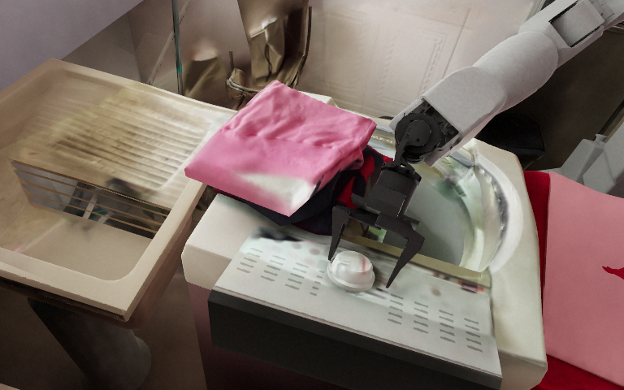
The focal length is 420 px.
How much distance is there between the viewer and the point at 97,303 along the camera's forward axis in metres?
0.70

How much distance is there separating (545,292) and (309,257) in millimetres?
476

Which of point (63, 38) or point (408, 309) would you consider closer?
point (408, 309)

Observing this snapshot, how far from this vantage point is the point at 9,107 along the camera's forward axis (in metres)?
1.03

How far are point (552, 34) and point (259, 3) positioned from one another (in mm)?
1087

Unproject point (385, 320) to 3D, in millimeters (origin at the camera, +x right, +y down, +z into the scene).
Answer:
(98, 167, 553)

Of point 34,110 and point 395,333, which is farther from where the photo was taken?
point 34,110

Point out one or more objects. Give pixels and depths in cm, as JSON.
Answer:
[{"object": "round white knob", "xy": [353, 264], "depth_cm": 59.2}, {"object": "beige laundry sink", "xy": [90, 318], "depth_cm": 100.7}, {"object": "folded pink garment", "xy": [252, 165], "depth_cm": 62.7}, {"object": "thin grey pole", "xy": [176, 12], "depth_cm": 162.9}]

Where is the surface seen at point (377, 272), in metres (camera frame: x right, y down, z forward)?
(0.100, 0.119, 0.636)

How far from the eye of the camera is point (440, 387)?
54.1 centimetres

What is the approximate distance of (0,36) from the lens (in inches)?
39.24

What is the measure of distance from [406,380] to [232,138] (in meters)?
0.43

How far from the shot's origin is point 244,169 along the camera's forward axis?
62.2cm

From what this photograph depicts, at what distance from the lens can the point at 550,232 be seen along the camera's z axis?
885 millimetres

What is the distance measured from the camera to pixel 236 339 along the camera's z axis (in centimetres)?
59.7

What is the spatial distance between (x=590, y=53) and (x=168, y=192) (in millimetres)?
1791

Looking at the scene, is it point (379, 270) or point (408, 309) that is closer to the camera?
point (408, 309)

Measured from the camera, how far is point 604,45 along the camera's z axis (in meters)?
1.72
